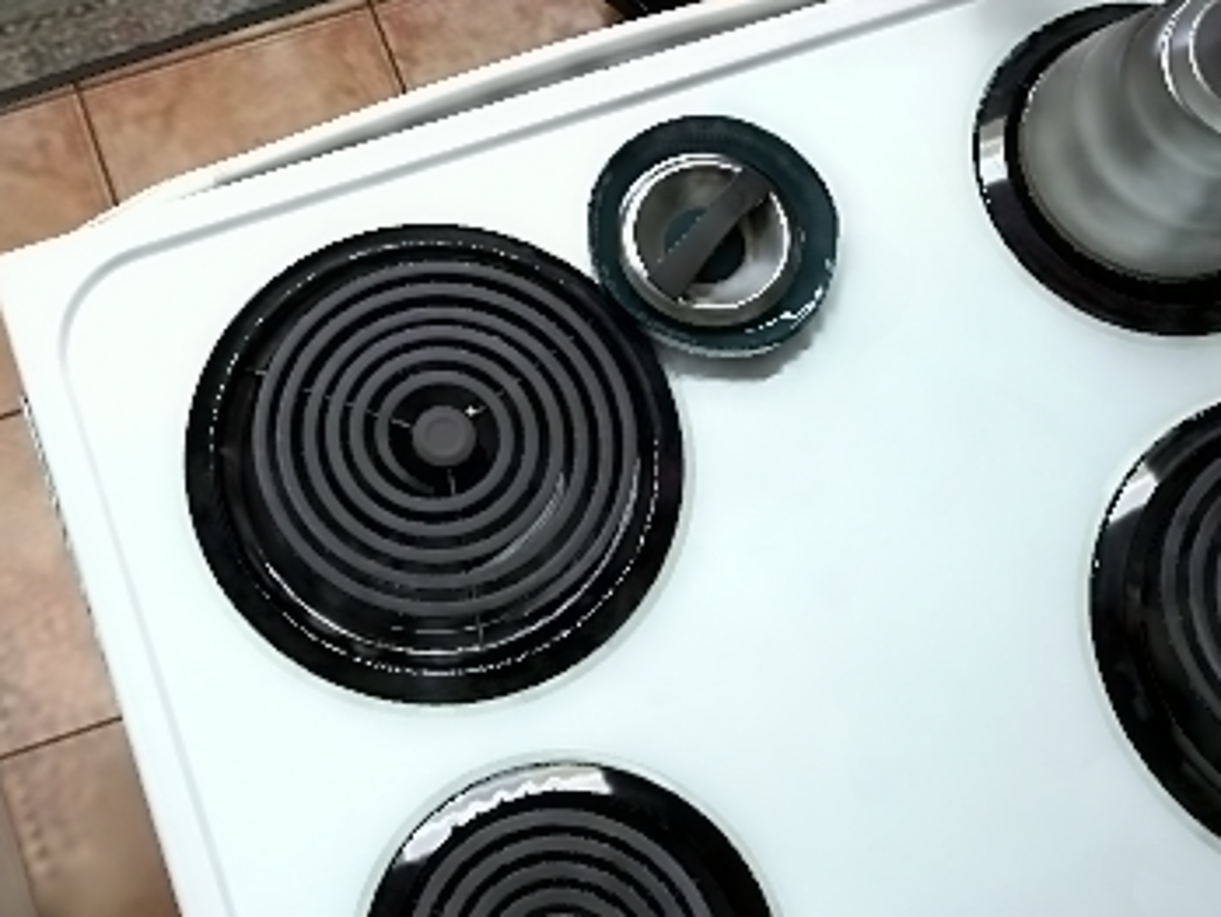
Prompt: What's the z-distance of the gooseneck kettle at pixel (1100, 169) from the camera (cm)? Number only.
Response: 79.4

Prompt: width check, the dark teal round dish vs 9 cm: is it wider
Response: yes

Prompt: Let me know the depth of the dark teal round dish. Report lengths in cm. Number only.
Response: 84.5

